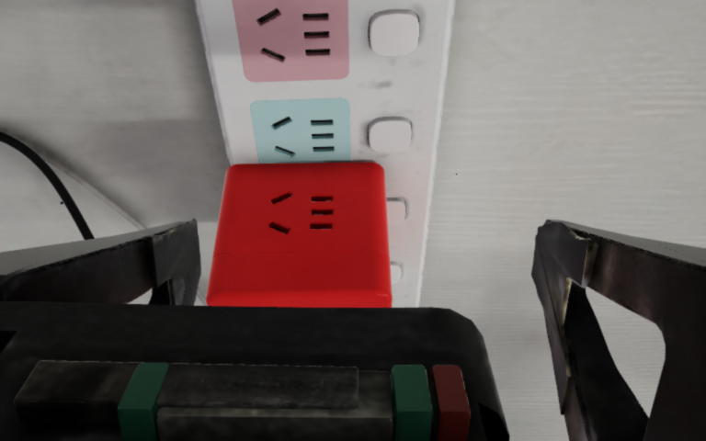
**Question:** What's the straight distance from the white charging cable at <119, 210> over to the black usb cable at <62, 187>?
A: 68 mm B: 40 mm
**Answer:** B: 40 mm

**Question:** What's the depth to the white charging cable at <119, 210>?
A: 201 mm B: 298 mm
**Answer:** B: 298 mm

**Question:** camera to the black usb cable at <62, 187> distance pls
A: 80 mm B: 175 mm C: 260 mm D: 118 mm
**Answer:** C: 260 mm

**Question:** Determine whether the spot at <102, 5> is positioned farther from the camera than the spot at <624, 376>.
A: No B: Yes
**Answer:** A: No

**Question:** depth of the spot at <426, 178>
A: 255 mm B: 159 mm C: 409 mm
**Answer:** A: 255 mm

